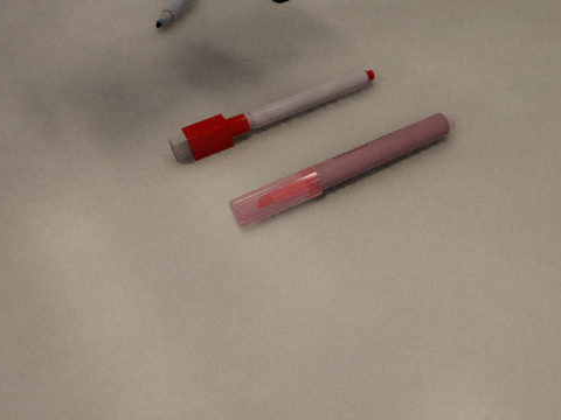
Q1. Please tell me the depth of the clear pink pen cap at (279, 198) as seen from the camera. Answer in a sentence.
A1. It's roughly 220 mm from the lens.

Q2. Find the difference in distance from the camera, the white pen at (170, 9) versus point (194, 188). Tell me briefly.
A2. About 124 mm.

Q3. Pick the farther one: the red pen cap at (196, 135) or point (452, 371). Tell me briefly.
A3. The red pen cap at (196, 135), by depth.

Q4. I'd like the distance from the camera to point (53, 347). Answer in a sentence.
A4. Point (53, 347) sits about 199 mm away.

